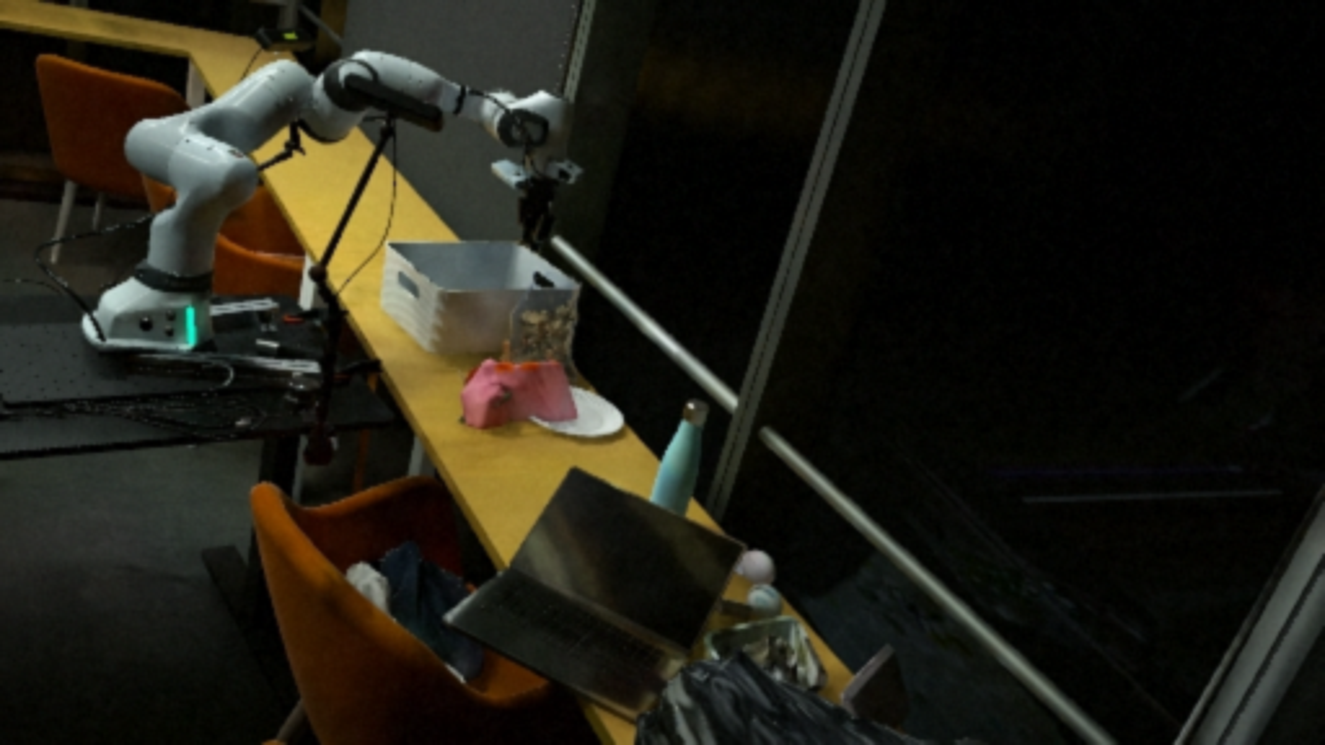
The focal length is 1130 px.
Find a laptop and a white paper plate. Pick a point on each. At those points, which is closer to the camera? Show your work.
Laptop: pixel (661, 578), depth ≈ 176.4 cm
White paper plate: pixel (588, 422), depth ≈ 235.7 cm
Comparison: 176.4 < 235.7
Closer: laptop
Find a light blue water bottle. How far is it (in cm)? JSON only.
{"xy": [663, 492], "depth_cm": 196.7}
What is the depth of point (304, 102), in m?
2.141
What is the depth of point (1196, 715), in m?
1.331
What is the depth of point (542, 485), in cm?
207.6
